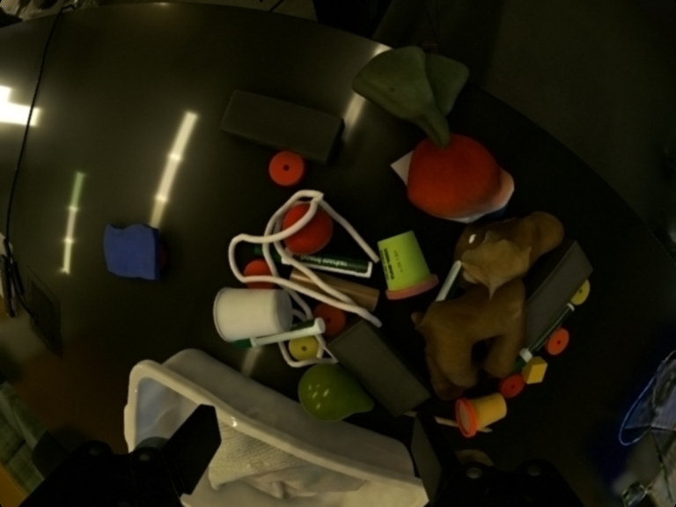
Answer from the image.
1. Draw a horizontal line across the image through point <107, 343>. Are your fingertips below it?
Yes.
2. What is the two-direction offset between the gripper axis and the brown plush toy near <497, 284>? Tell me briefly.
Shift 152mm to the right and 45mm up.
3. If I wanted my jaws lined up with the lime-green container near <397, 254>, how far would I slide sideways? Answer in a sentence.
With respect to the gripper tips, the lateral displacement of the lime-green container near <397, 254> is 63mm to the right.
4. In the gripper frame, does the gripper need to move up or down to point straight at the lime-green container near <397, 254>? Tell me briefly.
You'd move up.
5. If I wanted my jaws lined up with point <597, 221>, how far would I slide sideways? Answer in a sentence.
With respect to the gripper tips, the lateral displacement of point <597, 221> is 341mm to the right.
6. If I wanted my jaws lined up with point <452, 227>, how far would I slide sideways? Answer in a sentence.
With respect to the gripper tips, the lateral displacement of point <452, 227> is 130mm to the right.
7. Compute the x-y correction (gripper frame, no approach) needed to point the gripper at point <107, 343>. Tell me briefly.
Shift 369mm to the left and 79mm down.
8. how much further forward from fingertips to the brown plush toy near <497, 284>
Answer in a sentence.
Along the gripper's pointing direction, the brown plush toy near <497, 284> lies ahead of the fingertips by 113mm.
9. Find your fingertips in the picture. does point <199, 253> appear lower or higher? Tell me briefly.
Point <199, 253> is higher in the picture.
